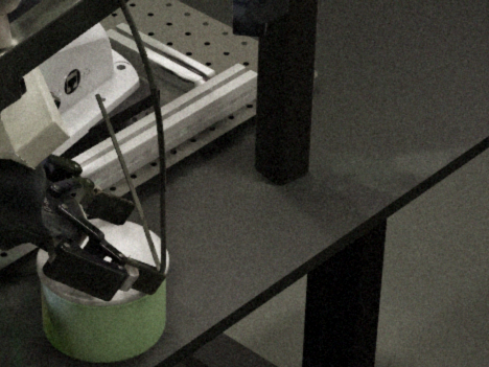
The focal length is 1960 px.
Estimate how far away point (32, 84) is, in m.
1.42
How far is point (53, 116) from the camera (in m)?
1.38
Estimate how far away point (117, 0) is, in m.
1.15
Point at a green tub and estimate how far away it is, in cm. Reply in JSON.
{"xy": [139, 317], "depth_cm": 152.9}
